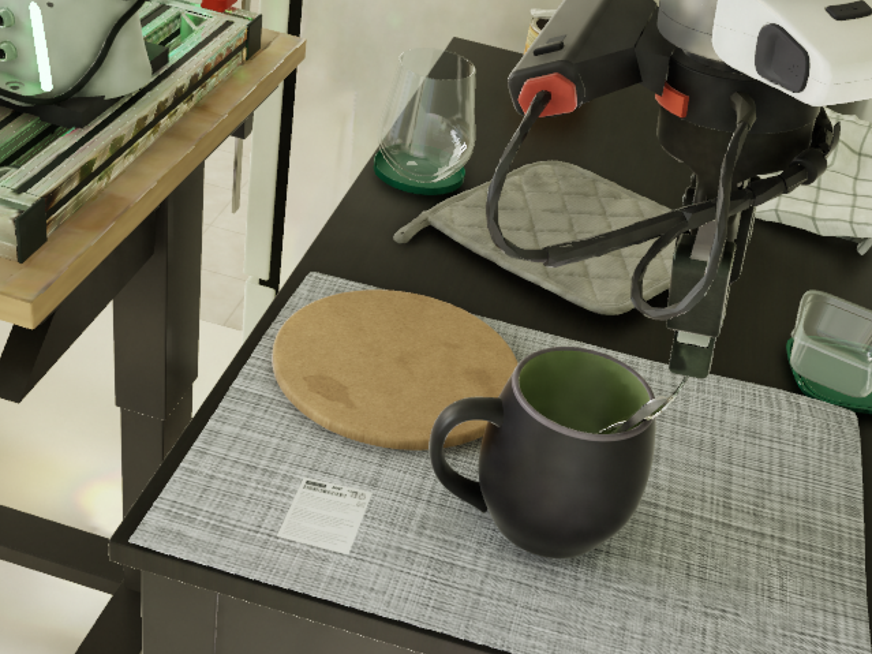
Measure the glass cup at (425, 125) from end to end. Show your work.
True size ≈ 12.2 cm
Endpoints: (424, 182), (427, 47)
Apparent size = √((427 - 424)² + (182 - 47)²) = 135 px
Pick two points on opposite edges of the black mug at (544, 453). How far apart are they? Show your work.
True size ≈ 12.6 cm
Endpoints: (492, 518), (620, 360)
Apparent size = √((620 - 492)² + (518 - 360)²) = 203 px
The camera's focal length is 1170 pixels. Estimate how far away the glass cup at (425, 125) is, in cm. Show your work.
Distance from the camera = focal length · true size / apparent size = 1170 · 12.2 / 135 = 105.7 cm
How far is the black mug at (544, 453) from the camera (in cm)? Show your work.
Distance from the camera = focal length · true size / apparent size = 1170 · 12.6 / 203 = 72.6 cm
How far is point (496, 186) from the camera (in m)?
0.492
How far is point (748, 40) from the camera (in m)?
0.502
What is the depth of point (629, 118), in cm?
129.3
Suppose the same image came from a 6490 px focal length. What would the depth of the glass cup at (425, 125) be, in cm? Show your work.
Distance from the camera = focal length · true size / apparent size = 6490 · 12.2 / 135 = 586.5 cm
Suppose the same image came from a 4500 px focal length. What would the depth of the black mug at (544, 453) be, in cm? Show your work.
Distance from the camera = focal length · true size / apparent size = 4500 · 12.6 / 203 = 279.3 cm
